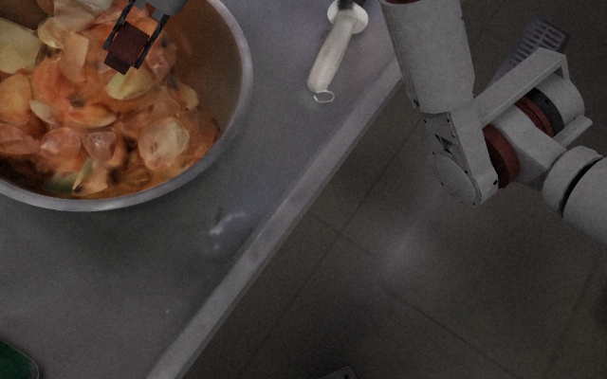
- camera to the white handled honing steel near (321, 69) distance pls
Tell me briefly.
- Close to 75.1 centimeters.
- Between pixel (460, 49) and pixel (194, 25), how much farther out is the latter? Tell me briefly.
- 27.6 centimeters behind.
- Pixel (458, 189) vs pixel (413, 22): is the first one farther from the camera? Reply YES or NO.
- YES
